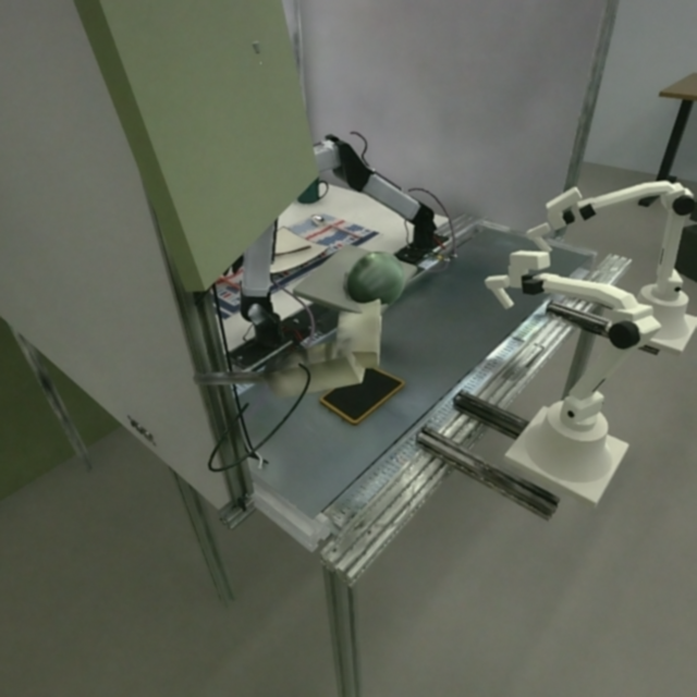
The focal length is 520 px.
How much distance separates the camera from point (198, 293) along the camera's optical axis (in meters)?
0.629

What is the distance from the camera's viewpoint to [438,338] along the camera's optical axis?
119.0cm

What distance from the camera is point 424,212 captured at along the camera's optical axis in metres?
1.447

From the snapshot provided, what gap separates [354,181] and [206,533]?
94.7 centimetres

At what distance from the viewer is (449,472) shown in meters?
0.910

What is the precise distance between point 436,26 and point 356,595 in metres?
1.527

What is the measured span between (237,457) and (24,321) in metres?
0.806

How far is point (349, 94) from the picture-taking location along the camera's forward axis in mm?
1845

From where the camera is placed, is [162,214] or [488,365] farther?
[488,365]

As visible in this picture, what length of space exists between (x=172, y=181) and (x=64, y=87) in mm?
246

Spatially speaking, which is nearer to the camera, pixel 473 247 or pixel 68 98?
pixel 68 98

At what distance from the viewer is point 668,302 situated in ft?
3.526

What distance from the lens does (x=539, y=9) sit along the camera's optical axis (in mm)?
1328

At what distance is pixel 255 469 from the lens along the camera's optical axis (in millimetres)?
900

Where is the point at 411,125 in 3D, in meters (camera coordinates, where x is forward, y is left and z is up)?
(1.739, -0.210, 0.745)

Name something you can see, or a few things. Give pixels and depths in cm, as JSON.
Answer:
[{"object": "white rectangular plate", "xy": [283, 236], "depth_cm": 159.6}]

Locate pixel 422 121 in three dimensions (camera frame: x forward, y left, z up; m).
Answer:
(1.704, -0.241, 0.745)

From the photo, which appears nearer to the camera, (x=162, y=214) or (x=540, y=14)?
(x=162, y=214)
